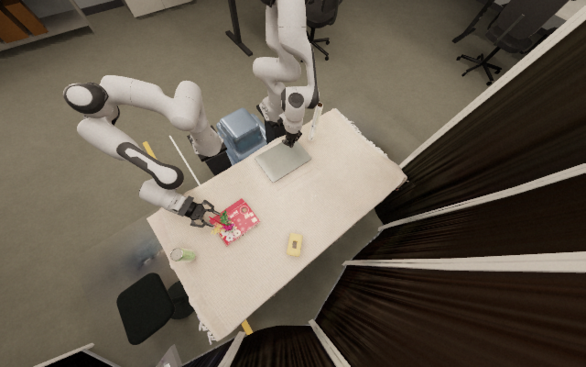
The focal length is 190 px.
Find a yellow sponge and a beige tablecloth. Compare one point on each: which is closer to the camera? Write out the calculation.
Yellow sponge: at (295, 251), depth: about 97.3 cm
Beige tablecloth: at (287, 204), depth: about 110.5 cm
Comparison: 97.3 < 110.5
Answer: yellow sponge
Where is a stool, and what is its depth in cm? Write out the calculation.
Position in the image: (136, 305)
Edges: (137, 281), (163, 326)
Size in pixels = sqrt((163 - 137)^2 + (326 - 281)^2) = 52 px
Actual size: about 30.2 cm
Depth = focal length * actual size / size in pixels = 190 * 30.2 / 52 = 110.3 cm
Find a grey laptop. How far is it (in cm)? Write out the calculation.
Position in the image: (297, 155)
Edges: (263, 170), (302, 146)
Size in pixels = sqrt((302 - 263)^2 + (170 - 146)^2) = 46 px
Actual size: about 29.5 cm
Depth = focal length * actual size / size in pixels = 190 * 29.5 / 46 = 121.8 cm
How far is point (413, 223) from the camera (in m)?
1.342
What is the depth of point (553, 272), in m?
0.405
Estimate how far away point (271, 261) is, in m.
0.979
